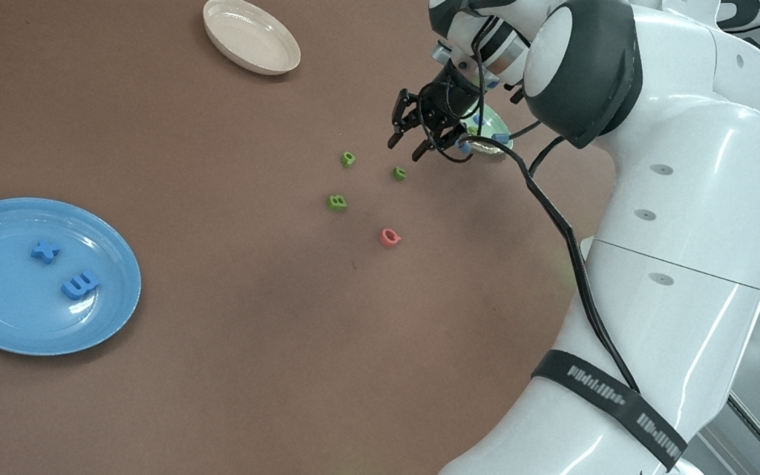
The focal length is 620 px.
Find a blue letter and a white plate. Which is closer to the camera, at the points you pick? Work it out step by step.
Blue letter: at (90, 280), depth ~ 69.8 cm
White plate: at (269, 38), depth ~ 124.8 cm
Depths: 69.8 < 124.8
Closer to the camera: blue letter
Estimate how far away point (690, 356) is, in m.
0.36
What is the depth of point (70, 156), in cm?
80.6
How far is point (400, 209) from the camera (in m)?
1.15
